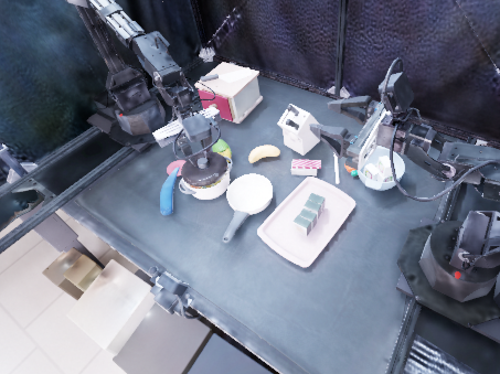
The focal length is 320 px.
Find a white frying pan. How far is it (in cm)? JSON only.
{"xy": [252, 188], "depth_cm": 84.8}
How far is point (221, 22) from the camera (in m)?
1.201
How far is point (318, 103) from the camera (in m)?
1.097
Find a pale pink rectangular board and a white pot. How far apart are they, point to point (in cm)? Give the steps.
Pale pink rectangular board: at (295, 243), depth ~ 73.2 cm
White pot: at (199, 194), depth ~ 80.7 cm
Offset across the image ~ 25.9 cm
Depth offset = 80.7 - 73.2 = 7.5 cm
Straight-line distance = sqrt(offset across the image**2 + depth offset**2) = sqrt(25.9**2 + 7.5**2) = 27.0 cm
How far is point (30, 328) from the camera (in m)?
1.343
